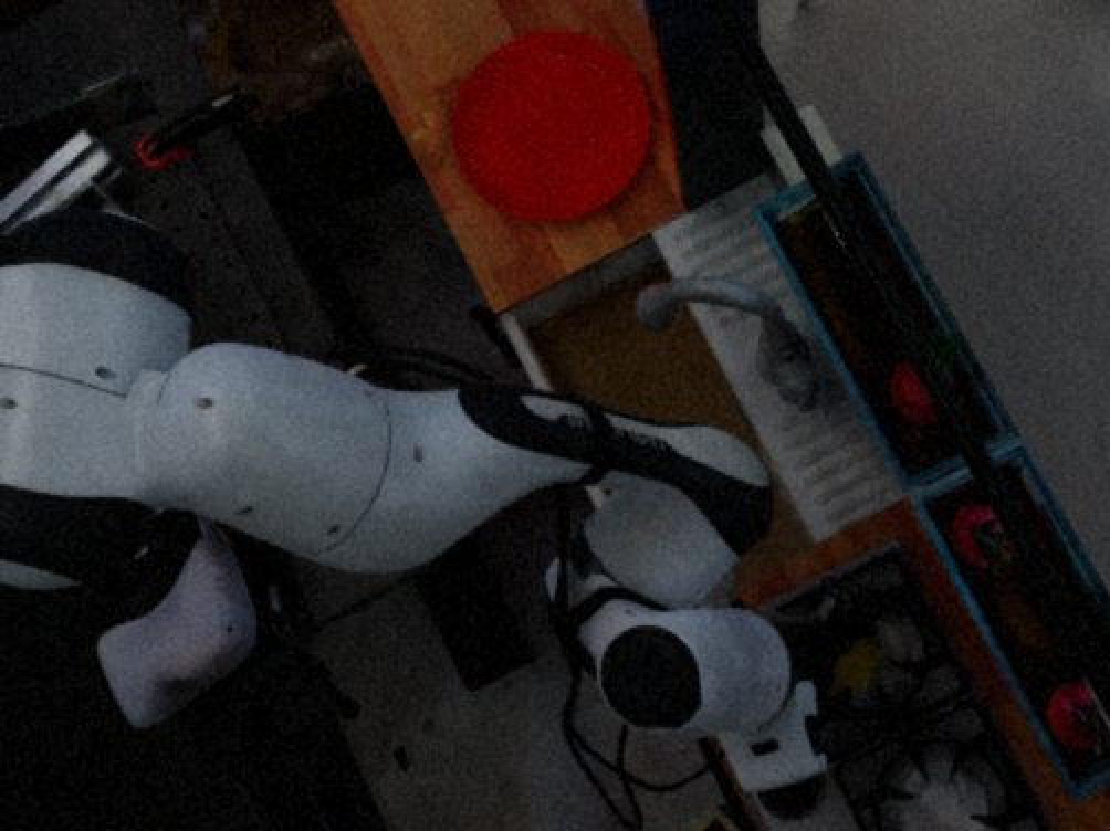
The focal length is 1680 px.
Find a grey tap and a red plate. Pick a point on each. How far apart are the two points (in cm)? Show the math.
Grey tap: at (664, 310), depth ≈ 133.8 cm
Red plate: at (545, 104), depth ≈ 154.6 cm
Offset in the image plane ≈ 24.5 cm
Depth offset = 154.6 - 133.8 = 20.8 cm
Distance = sqrt(offset in the image plane^2 + depth offset^2) = sqrt(24.5^2 + 20.8^2) = 32.1 cm
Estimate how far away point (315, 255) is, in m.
2.120
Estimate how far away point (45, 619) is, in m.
1.383
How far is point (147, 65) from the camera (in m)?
1.447
